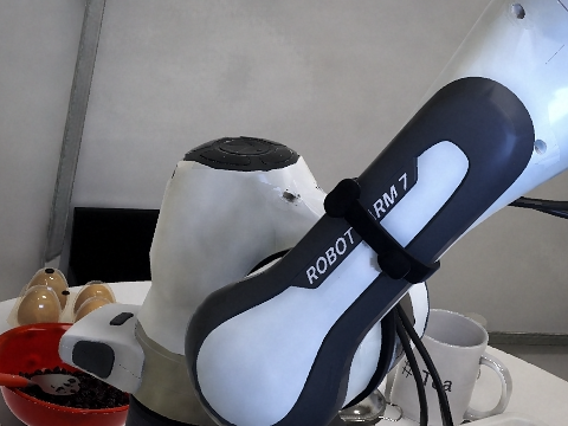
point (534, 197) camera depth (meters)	2.30
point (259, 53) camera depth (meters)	2.06
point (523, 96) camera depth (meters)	0.88
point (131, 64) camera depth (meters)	2.01
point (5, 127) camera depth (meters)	2.01
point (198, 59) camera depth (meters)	2.04
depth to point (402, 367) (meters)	1.74
